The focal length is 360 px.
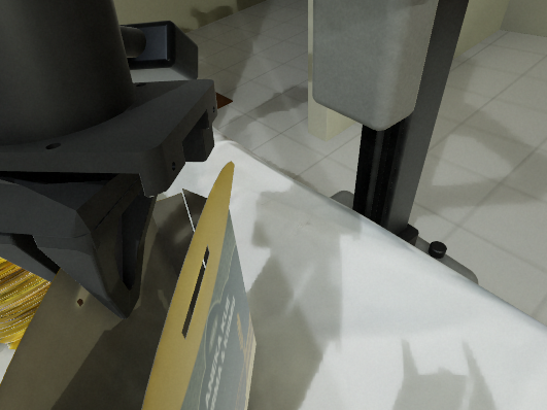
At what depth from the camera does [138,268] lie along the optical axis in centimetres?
16.4

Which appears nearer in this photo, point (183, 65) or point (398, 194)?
point (183, 65)

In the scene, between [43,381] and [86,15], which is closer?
[86,15]

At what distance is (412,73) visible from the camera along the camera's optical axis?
56.1 centimetres

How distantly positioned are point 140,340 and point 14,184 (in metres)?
0.121

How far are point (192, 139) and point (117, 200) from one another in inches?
1.39

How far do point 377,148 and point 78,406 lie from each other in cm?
74.3

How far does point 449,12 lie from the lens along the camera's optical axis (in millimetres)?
598

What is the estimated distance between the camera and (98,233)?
103mm

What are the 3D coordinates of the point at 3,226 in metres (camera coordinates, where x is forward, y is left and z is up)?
(0.100, 0.085, -0.007)

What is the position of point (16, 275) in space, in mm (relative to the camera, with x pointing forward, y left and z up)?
(312, 247, -68)

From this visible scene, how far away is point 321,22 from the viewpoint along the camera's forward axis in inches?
22.33

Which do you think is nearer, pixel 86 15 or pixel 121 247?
pixel 86 15

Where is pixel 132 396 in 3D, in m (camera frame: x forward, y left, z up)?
(0.181, 0.074, -0.098)

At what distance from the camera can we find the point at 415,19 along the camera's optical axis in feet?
1.615

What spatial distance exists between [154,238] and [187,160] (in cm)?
7.9

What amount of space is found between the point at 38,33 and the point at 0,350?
0.377m

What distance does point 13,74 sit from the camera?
0.262 ft

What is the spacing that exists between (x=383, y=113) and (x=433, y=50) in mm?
156

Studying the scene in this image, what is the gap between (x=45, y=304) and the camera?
0.373ft

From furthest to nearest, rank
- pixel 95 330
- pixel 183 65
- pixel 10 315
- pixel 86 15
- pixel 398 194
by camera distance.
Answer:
pixel 398 194 > pixel 10 315 > pixel 183 65 > pixel 95 330 > pixel 86 15

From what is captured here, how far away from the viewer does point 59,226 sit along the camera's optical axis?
0.321ft

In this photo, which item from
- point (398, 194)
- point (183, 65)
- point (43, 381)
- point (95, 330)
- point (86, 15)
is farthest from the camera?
point (398, 194)
